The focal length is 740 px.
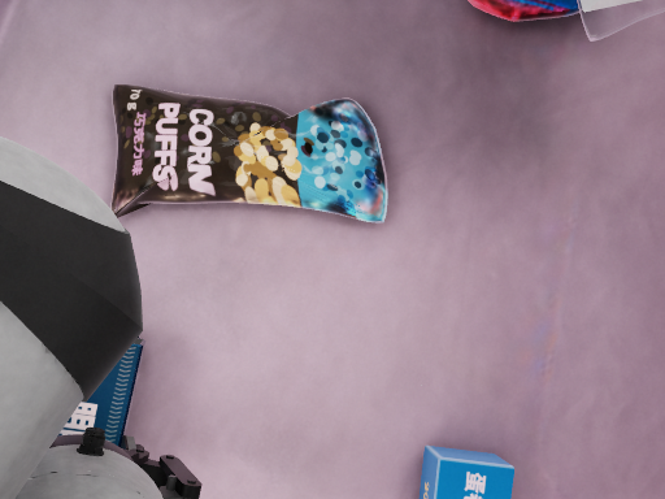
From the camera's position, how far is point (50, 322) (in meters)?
0.190

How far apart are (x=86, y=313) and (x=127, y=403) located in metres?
0.315

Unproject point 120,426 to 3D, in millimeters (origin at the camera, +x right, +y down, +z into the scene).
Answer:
(-141, 118, 490)

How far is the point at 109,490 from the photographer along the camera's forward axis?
0.277 m

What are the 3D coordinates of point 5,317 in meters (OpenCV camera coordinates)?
(-0.081, 0.017, 0.184)

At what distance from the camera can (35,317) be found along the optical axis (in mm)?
188

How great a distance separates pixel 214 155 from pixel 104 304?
0.318 metres

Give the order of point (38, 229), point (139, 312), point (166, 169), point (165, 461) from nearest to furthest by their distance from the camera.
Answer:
point (38, 229), point (139, 312), point (165, 461), point (166, 169)

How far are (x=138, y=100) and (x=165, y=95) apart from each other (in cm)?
1.9

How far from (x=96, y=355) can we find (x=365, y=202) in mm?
344

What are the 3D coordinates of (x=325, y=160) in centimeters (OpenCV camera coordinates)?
(-0.5, -6.3, 52.3)

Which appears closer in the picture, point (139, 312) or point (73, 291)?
point (73, 291)

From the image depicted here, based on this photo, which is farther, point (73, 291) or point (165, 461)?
point (165, 461)

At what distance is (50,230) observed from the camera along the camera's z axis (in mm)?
189

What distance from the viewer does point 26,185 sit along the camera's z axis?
19.3 centimetres

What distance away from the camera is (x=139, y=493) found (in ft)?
0.949

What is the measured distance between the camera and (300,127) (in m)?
0.516

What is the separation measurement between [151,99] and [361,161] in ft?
0.505

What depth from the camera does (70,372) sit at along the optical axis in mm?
202

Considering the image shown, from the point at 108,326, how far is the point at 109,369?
0.077ft

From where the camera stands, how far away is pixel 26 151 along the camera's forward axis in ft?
0.701

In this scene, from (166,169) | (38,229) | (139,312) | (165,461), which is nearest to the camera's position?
(38,229)

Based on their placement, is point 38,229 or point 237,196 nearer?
point 38,229
